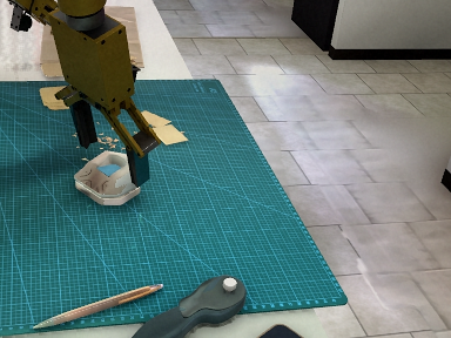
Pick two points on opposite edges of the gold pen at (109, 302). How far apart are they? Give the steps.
Physical span ≈ 14.2 cm
Edges: (32, 328), (162, 285)
Apparent span = √((162 - 32)² + (328 - 285)²) = 137 px
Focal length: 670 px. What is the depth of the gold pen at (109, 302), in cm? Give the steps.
Distance = focal length · physical span / apparent span = 670 · 14.2 / 137 = 69.4 cm
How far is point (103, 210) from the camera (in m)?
0.846
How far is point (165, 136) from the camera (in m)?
1.020
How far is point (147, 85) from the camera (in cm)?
118.4
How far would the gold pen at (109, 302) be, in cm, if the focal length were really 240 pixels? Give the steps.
Distance = focal length · physical span / apparent span = 240 · 14.2 / 137 = 24.9 cm
